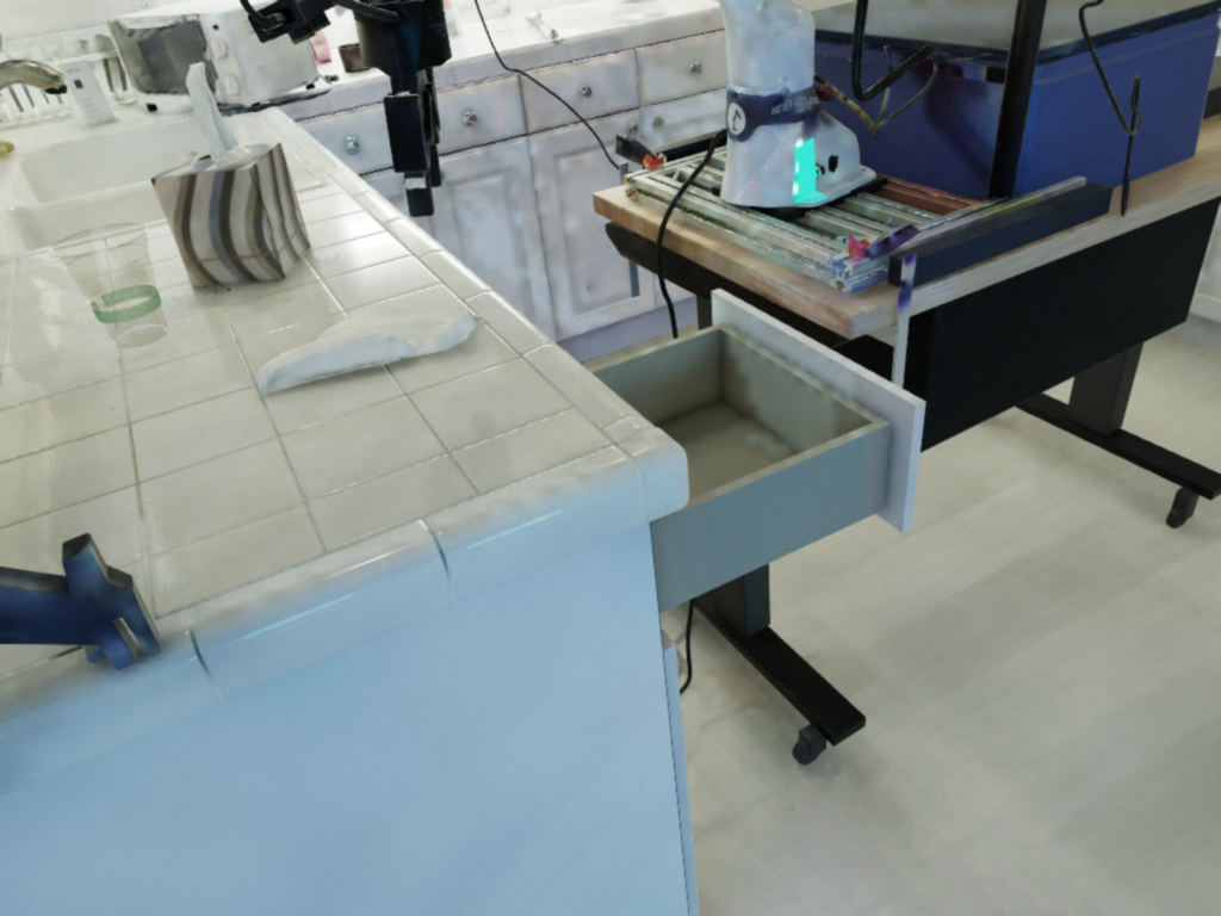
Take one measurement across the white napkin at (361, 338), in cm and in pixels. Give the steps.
Real size ≈ 18.9 cm
Edges: (269, 361), (470, 312)
Apparent size = √((470 − 269)² + (361 − 312)²) = 207 px
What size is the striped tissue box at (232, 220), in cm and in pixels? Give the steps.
Real size ≈ 13.9 cm
Edges: (215, 159), (251, 283)
Apparent size = √((251 − 215)² + (283 − 159)²) = 129 px
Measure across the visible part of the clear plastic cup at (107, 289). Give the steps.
Real size ≈ 12.8 cm
Edges: (94, 226), (121, 348)
Apparent size = √((121 − 94)² + (348 − 226)²) = 125 px
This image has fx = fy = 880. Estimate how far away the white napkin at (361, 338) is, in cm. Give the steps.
Distance = focal length × real size / apparent size = 880 × 18.9 / 207 = 80.3 cm
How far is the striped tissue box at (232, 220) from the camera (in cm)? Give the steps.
Distance = focal length × real size / apparent size = 880 × 13.9 / 129 = 94.8 cm
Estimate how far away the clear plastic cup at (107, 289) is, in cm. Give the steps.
Distance = focal length × real size / apparent size = 880 × 12.8 / 125 = 90.1 cm
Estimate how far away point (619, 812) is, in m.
0.85
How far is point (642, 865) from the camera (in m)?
0.91
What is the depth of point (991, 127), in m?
1.15
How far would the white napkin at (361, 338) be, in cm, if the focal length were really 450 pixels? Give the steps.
Distance = focal length × real size / apparent size = 450 × 18.9 / 207 = 41.1 cm
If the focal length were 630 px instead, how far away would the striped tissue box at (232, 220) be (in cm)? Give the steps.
Distance = focal length × real size / apparent size = 630 × 13.9 / 129 = 67.9 cm
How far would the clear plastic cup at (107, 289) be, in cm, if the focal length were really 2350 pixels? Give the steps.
Distance = focal length × real size / apparent size = 2350 × 12.8 / 125 = 240.6 cm
